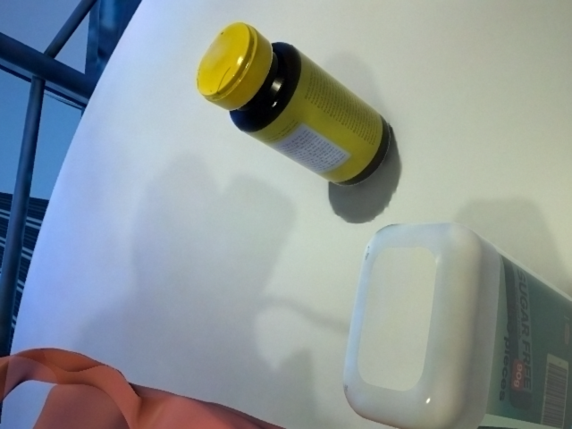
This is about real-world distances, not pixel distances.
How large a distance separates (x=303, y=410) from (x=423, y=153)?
0.153 metres

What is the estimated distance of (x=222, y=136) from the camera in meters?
0.442

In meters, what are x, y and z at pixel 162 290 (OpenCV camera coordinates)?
(-0.099, 0.060, 0.429)

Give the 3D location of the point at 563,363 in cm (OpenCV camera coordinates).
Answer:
(9.7, 5.2, 18.8)

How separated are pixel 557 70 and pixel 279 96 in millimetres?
131

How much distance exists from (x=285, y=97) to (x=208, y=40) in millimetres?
298

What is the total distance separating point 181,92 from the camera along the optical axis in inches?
20.61

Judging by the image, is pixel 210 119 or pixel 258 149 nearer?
pixel 258 149

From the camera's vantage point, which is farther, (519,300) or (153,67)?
(153,67)

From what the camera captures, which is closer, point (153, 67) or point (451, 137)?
point (451, 137)

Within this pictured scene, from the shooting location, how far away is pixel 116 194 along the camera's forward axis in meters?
0.551

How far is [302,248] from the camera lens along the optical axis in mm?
332

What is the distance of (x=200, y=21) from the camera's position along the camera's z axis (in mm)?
547

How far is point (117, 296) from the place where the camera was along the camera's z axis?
18.80 inches

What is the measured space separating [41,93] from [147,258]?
3.986 ft

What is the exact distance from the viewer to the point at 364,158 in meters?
0.296

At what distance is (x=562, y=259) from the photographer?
221 millimetres
